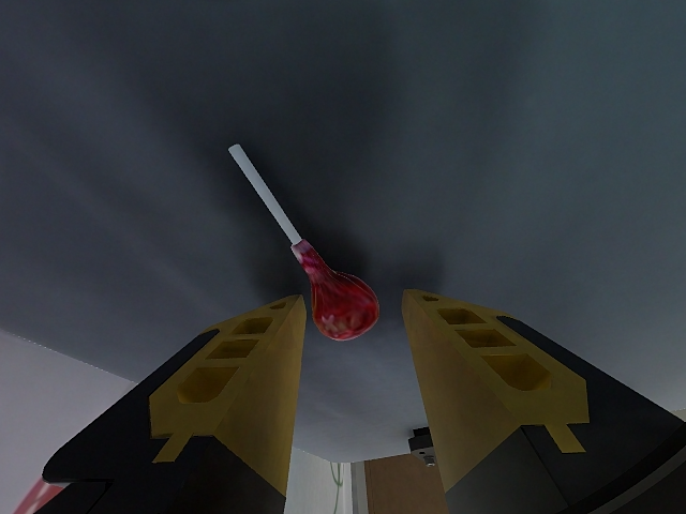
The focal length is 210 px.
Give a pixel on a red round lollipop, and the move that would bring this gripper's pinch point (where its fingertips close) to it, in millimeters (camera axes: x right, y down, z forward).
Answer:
(340, 312), offset (-6, -1, -24)

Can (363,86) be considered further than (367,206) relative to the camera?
No

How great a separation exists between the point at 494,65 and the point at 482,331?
7.1cm

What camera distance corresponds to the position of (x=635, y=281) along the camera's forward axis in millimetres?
105

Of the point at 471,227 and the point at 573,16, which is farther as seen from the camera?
the point at 471,227

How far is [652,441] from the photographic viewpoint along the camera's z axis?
0.03 m

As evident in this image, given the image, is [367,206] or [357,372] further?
[357,372]

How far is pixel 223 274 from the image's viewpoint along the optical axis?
0.305 feet

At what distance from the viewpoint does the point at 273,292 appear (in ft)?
0.33

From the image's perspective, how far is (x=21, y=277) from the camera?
0.09 metres

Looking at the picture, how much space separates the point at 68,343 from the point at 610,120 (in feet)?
0.83

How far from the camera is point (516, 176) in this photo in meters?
0.07

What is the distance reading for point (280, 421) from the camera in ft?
0.21

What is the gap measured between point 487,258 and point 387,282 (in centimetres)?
4.4

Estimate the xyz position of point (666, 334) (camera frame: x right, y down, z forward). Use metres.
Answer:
(0.207, 0.050, 0.136)

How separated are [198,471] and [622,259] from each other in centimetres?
16.5

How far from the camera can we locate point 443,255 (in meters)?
0.09

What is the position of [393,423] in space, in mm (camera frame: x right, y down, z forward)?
(52, 170, 216)
